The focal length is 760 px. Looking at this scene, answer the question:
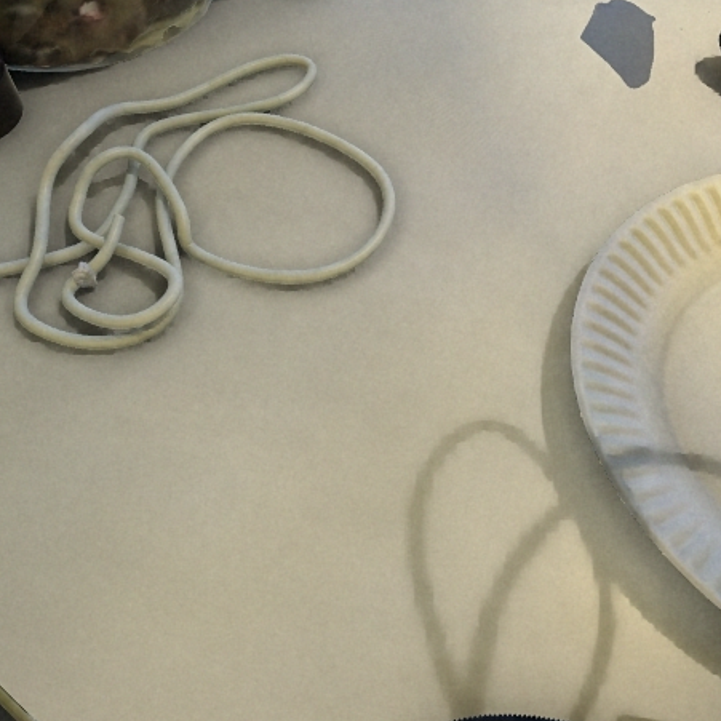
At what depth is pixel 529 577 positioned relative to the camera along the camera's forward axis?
0.27 m

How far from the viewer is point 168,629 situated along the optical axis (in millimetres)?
258

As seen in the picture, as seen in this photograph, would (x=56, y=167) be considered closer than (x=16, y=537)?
No

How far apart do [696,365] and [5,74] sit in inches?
13.17

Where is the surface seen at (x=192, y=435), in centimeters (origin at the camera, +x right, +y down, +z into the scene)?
(-6.4, 2.9, 29.2)

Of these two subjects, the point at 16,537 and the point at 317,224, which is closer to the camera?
the point at 16,537

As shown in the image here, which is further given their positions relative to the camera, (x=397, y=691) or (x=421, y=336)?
(x=421, y=336)

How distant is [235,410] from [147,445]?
35 millimetres

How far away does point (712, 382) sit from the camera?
11.97 inches

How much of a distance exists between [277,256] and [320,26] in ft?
0.51

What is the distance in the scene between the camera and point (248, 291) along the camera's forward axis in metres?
0.33

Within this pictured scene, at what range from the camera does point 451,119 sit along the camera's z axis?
37.7 cm

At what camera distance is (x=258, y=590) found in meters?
0.26

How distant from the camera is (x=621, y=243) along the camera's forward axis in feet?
1.05

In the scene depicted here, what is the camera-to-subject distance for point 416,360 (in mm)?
310

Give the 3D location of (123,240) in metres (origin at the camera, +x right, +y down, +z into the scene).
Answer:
(-0.105, -0.053, 0.338)

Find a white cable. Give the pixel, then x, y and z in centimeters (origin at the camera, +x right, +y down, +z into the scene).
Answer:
(170, 309), at (-7.7, -2.1, 30.7)

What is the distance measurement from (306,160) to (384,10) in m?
0.12
